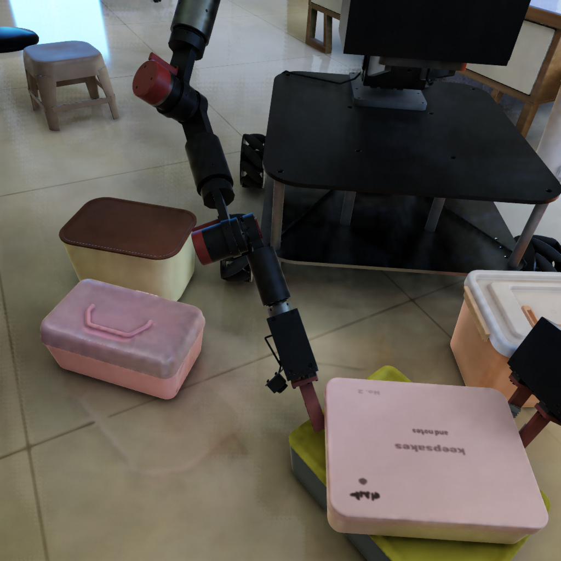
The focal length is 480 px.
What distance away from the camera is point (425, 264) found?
955 millimetres

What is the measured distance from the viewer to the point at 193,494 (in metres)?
0.719

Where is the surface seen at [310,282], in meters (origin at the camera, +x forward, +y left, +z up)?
(1.097, -0.069, -0.006)

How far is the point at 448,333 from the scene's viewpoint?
1.004m

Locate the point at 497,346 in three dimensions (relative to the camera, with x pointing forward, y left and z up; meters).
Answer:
(0.756, -0.343, -0.105)

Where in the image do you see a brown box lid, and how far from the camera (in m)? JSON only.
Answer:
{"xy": [140, 230], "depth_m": 0.968}

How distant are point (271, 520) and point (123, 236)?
0.588 metres

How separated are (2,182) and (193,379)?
0.896 m

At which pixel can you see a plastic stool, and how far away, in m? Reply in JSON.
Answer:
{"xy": [61, 61], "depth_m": 1.496}

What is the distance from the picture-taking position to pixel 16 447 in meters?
0.759

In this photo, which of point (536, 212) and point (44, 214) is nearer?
point (536, 212)

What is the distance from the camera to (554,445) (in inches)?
32.25

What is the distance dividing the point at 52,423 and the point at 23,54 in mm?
1309

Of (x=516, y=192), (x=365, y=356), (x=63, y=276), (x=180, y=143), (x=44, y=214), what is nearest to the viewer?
(x=516, y=192)

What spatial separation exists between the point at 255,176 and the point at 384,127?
40.1 centimetres

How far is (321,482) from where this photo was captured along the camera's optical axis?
662mm

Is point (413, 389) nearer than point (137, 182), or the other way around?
point (413, 389)

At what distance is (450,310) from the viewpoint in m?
1.055

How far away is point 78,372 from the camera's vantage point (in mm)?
868

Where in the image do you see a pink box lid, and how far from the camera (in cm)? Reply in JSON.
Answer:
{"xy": [478, 451], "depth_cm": 62.3}
